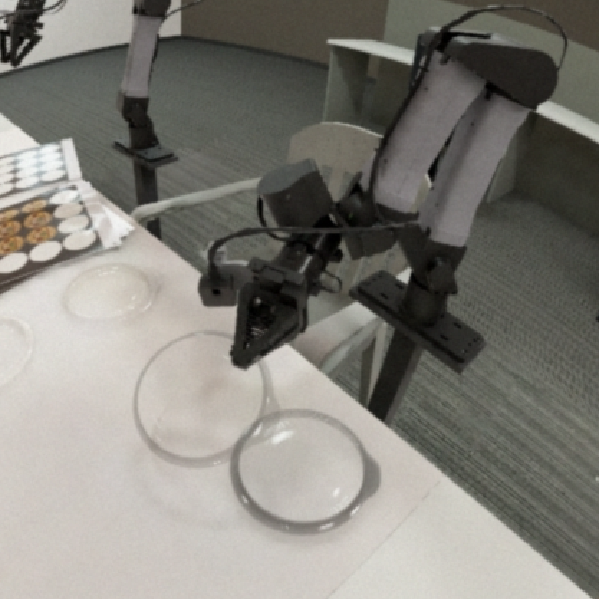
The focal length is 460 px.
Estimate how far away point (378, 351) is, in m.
1.182
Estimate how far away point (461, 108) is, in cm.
40.1
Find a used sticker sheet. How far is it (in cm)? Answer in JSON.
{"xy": [3, 168], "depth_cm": 99.6}
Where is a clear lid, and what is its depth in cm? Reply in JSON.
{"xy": [224, 410], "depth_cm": 45.0}
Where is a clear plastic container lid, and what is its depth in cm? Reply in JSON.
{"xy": [128, 293], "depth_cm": 65.8}
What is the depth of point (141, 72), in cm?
86.6
